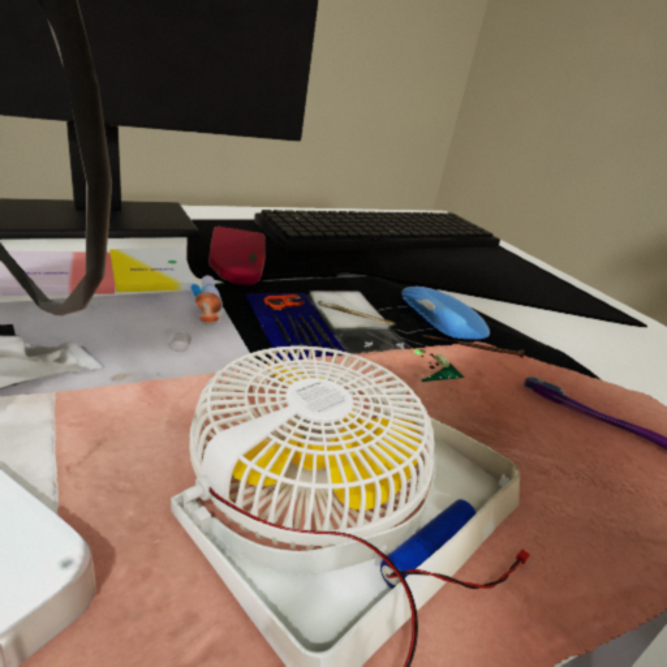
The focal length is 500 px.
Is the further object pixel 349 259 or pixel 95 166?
pixel 349 259

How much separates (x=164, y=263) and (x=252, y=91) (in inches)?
10.97

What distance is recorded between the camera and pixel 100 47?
0.58 meters

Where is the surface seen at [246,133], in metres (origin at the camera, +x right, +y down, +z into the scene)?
(-0.122, -0.281, 0.707)

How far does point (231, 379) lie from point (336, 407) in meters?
0.07

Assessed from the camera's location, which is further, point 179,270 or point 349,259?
point 349,259

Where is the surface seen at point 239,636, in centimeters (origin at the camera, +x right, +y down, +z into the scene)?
(-4.6, 14.7, 24.5)

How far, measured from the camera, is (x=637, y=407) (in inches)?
19.57

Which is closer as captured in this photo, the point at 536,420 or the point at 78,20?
the point at 78,20

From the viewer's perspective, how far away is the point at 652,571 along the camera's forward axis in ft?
1.05

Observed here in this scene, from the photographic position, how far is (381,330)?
54.5 cm

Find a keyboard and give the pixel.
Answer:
[425, 226]

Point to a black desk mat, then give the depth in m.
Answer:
(467, 267), 0.769 m

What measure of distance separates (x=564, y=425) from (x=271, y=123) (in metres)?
0.55

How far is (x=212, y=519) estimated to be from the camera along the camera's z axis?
0.939 feet

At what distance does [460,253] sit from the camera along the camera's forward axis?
82.5 centimetres

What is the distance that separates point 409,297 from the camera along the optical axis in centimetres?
60.0

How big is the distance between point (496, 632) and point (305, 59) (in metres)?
0.69

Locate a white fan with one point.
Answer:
[295,459]

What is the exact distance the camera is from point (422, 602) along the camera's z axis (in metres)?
0.27

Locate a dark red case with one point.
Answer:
(241, 267)
